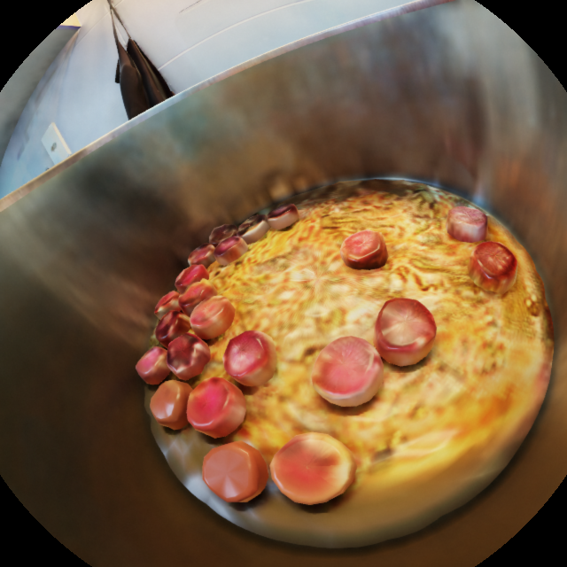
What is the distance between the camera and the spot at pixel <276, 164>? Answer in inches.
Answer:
Approximately 6.2 inches.
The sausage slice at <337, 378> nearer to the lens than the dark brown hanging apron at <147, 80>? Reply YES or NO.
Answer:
YES.
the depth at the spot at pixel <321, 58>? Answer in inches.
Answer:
Looks like 3.8 inches.
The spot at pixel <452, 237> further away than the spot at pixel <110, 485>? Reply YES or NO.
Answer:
YES.
